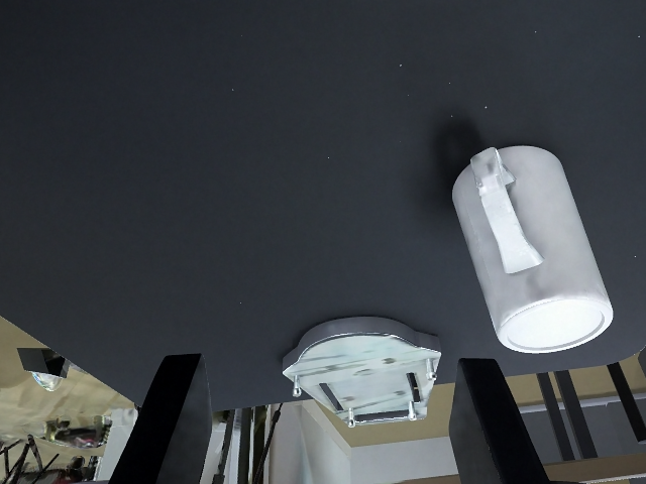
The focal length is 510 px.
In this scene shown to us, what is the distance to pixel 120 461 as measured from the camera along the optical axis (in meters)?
0.08

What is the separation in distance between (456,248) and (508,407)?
38.4 cm

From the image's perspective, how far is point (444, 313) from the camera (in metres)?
0.55

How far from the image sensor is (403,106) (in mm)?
337

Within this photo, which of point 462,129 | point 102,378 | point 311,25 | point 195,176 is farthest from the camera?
point 102,378

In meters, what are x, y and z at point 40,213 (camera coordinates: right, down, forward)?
(-0.228, -0.023, 0.416)

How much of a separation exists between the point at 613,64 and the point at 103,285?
0.46 meters

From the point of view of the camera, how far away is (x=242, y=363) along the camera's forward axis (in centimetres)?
63.4

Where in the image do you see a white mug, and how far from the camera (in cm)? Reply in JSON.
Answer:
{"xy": [491, 204], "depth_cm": 30.9}

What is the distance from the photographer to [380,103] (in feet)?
1.10

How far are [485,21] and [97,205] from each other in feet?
1.03

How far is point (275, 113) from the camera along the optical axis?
0.34 m

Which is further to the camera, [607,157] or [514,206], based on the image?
[607,157]

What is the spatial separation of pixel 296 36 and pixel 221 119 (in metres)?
0.08

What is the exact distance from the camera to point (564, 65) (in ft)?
1.03

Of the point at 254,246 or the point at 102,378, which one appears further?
the point at 102,378

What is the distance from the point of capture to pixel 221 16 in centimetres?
28.9

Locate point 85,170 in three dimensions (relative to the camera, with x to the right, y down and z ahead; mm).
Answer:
(-176, -53, 380)

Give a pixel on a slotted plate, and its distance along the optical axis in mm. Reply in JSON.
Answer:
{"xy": [344, 358], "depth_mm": 579}
